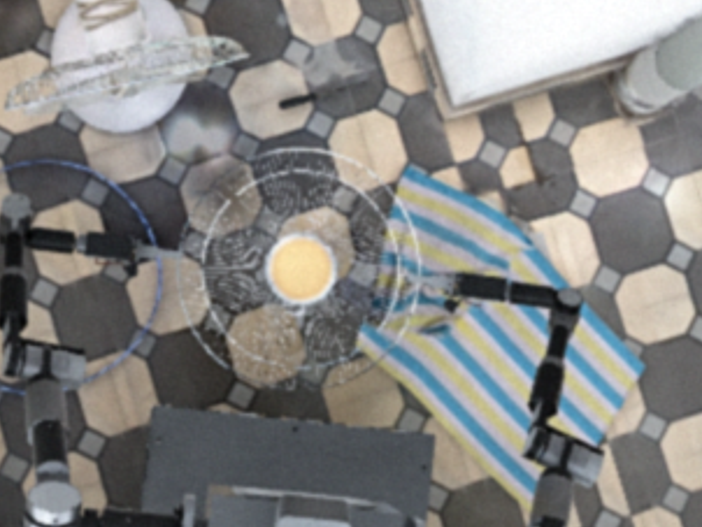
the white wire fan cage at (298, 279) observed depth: 15 ft
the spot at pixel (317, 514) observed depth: 12 ft
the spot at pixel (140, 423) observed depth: 16 ft
